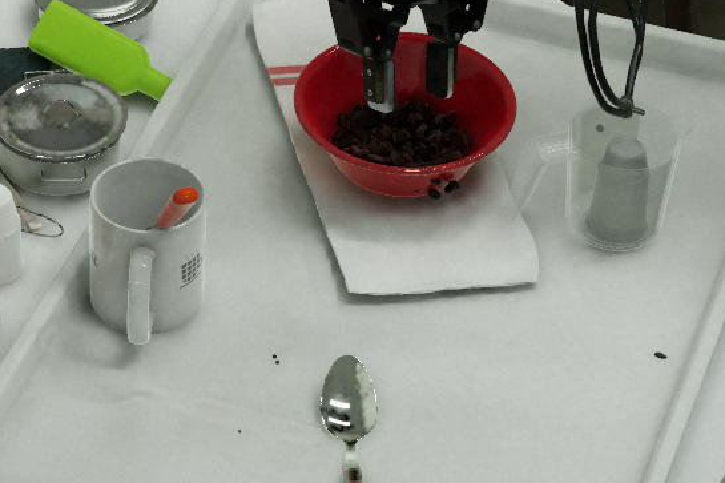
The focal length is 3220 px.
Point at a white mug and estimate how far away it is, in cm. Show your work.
Pixel: (127, 268)
Opposite edges: (90, 250), (204, 250)
Apparent span = 204 − 90 = 114 px
Real span ≈ 7.9 cm
Depth = focal length × real span / apparent span = 3220 × 7.9 / 114 = 223.1 cm
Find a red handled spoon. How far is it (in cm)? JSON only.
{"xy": [355, 394], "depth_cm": 218.2}
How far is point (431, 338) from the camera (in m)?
2.242
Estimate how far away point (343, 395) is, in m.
2.182
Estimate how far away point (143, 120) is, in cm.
243.5
